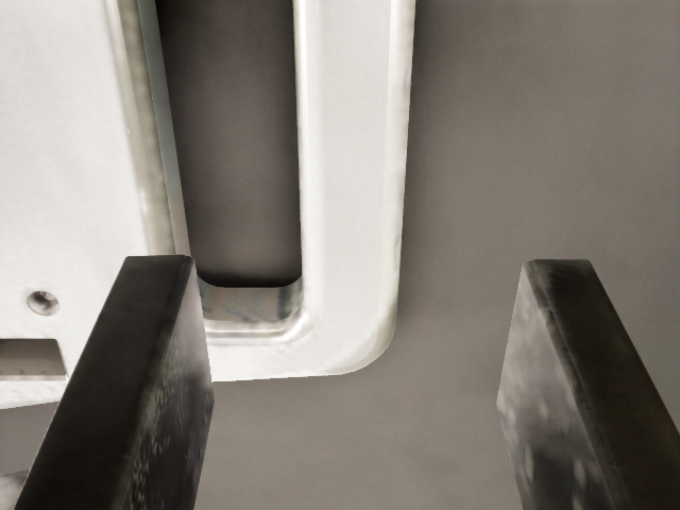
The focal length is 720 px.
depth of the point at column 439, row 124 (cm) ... 15.2
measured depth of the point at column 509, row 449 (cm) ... 7.8
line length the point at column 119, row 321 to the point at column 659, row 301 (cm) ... 15.2
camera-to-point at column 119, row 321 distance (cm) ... 6.4
